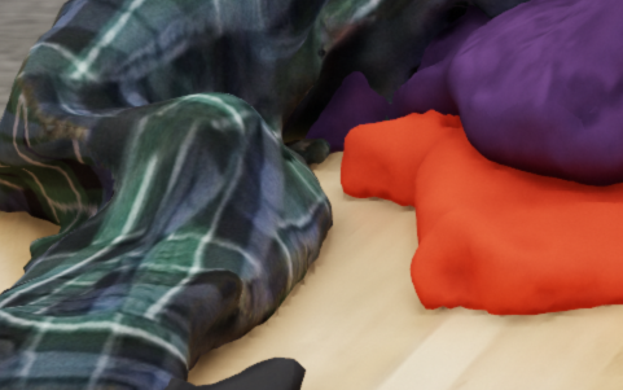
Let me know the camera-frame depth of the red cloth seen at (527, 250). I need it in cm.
Approximately 92.0 centimetres.

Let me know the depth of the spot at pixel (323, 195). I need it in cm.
Approximately 101.5 centimetres.

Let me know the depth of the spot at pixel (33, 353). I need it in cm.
Approximately 86.8 centimetres.

